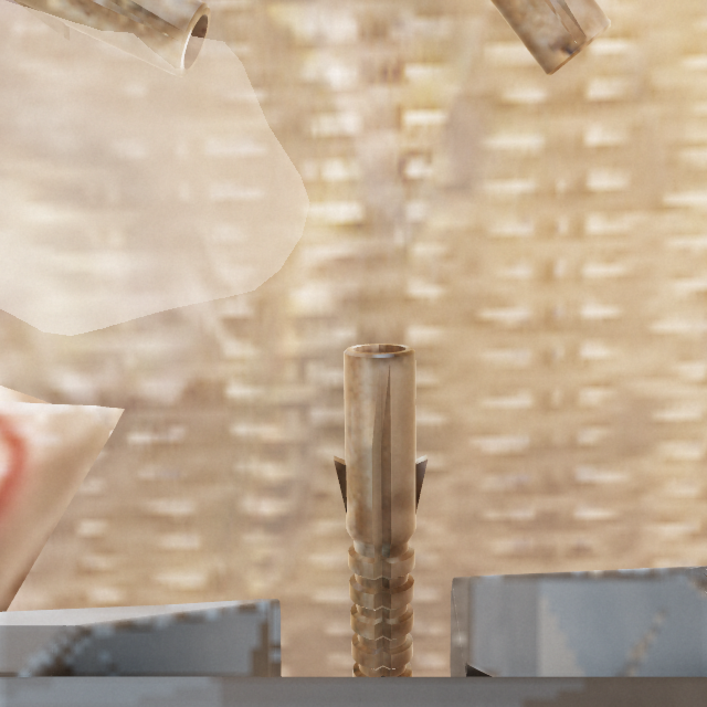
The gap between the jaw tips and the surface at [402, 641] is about 1 centimeter.
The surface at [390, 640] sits 12 centimeters from the camera.
